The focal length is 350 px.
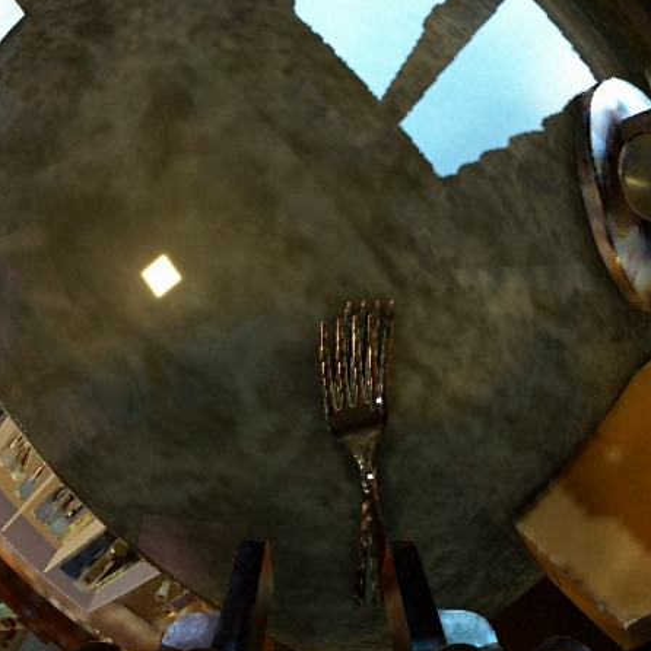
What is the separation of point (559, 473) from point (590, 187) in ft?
0.605

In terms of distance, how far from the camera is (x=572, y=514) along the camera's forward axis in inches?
6.03

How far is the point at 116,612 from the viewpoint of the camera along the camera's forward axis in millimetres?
293

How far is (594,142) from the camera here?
147mm

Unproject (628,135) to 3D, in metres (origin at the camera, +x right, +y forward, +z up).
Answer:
(0.193, 0.139, 0.119)

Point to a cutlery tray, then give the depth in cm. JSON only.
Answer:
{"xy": [37, 542], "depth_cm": 26.8}

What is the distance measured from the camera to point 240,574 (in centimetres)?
6.8

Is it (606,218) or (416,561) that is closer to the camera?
(416,561)

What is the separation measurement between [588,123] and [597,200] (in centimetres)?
5.1

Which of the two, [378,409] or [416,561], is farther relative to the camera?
[378,409]

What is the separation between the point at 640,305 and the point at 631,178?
10.4 centimetres

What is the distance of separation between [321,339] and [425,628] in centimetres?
9.9

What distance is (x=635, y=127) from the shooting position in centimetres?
13.1

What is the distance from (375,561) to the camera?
16.0 centimetres

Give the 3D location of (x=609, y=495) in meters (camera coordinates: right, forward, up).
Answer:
(0.168, 0.142, -0.103)

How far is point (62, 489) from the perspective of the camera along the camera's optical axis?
270 millimetres

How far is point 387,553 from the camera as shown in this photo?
0.081 m

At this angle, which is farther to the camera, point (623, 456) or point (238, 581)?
point (623, 456)

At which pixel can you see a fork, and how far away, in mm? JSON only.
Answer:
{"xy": [386, 339], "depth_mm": 139}
